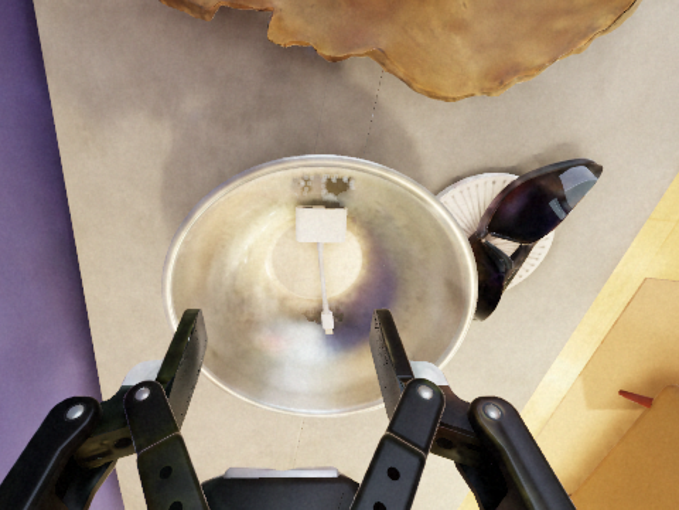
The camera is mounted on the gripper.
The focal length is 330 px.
<question>If I drew a straight line from the black sunglasses at pixel (x=528, y=197) to point (x=218, y=456), how long would it be?
(a) 42cm (b) 66cm</question>
<answer>(a)</answer>
<question>How much distance lies between point (x=625, y=422) and the white dongle at pixel (x=316, y=218), point to point?
(a) 423cm (b) 194cm</question>
<answer>(b)</answer>
<question>Measure how far point (x=210, y=488) and point (x=526, y=187) are from each other.
(a) 55cm (b) 25cm</question>
<answer>(b)</answer>
<question>What depth would a depth sensor at the camera report for the white dongle at pixel (x=316, y=218)?
(a) 82cm (b) 45cm (c) 13cm (d) 24cm</question>
<answer>(d)</answer>
